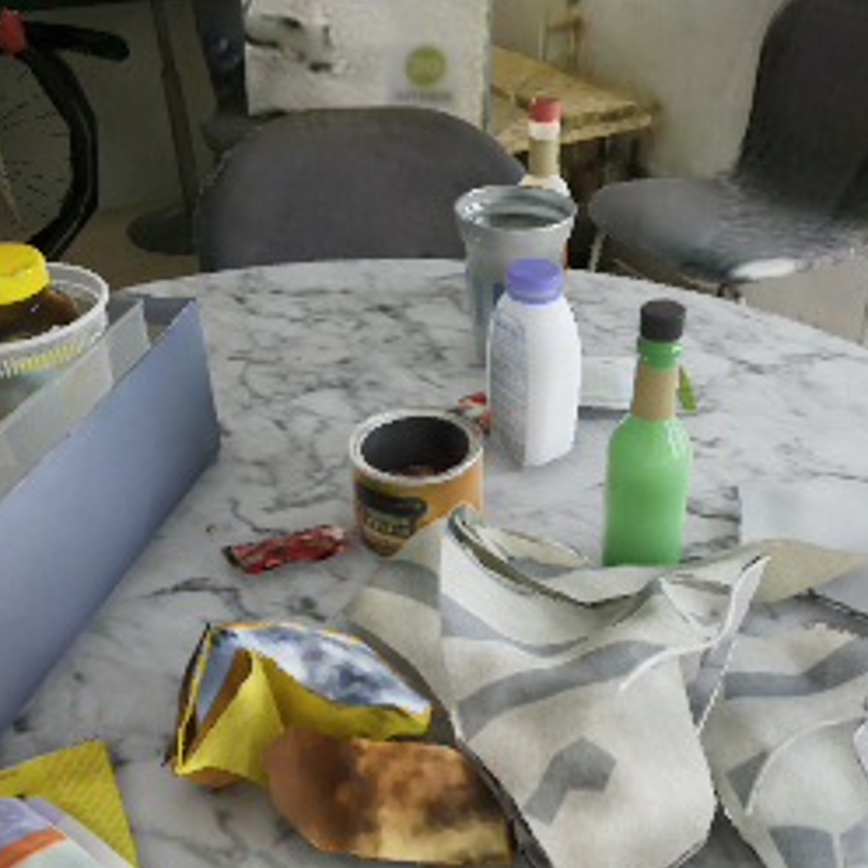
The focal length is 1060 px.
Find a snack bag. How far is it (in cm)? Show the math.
Pixel: (299, 747)
Endpoints: (186, 666), (506, 830)
Apparent size = sqrt((506 - 186)^2 + (830 - 666)^2) = 360 px
Physical size ≈ 16.3 cm
Depth = focal length * physical size / apparent size = 1060 * 16.3 / 360 = 48.0 cm
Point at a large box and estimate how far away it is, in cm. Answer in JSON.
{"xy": [50, 540], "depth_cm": 56.6}
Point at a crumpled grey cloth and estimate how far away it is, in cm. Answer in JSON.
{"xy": [502, 659], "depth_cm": 50.9}
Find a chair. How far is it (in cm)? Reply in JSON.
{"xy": [827, 159], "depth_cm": 188.6}
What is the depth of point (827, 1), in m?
1.815
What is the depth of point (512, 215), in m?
0.854
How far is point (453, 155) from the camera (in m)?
1.263
